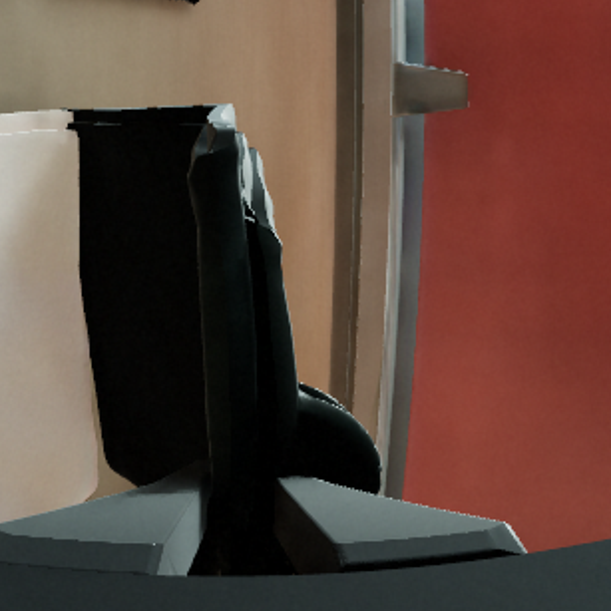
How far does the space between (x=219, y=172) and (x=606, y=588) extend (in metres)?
0.069

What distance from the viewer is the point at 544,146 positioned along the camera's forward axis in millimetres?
671

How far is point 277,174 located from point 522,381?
1.248ft

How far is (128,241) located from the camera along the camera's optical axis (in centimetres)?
21.0

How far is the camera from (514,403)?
744 mm

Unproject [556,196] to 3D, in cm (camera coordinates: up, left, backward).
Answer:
(9.7, -24.3, -68.0)

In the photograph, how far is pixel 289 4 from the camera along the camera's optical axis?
1.607ft

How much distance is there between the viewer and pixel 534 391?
28.97 inches

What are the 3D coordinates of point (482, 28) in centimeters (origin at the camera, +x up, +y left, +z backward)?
(25.6, -17.4, -65.5)

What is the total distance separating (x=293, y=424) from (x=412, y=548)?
0.047 meters

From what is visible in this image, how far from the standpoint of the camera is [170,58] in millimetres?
320

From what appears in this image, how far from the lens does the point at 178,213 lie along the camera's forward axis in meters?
0.188

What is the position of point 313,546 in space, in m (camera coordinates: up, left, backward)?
(-0.027, -0.001, -0.080)

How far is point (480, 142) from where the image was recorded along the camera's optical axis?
0.685 meters

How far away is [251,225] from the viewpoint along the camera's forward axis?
103 millimetres
